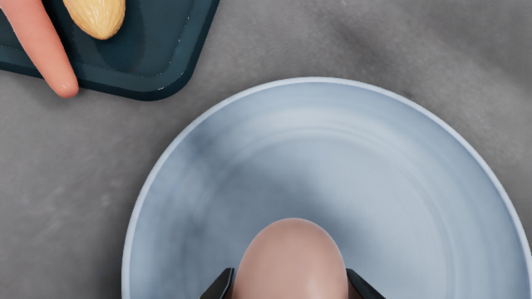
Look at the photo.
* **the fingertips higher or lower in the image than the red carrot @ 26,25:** Lower.
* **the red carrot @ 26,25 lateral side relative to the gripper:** Left.
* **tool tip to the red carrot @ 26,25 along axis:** 96 millimetres.
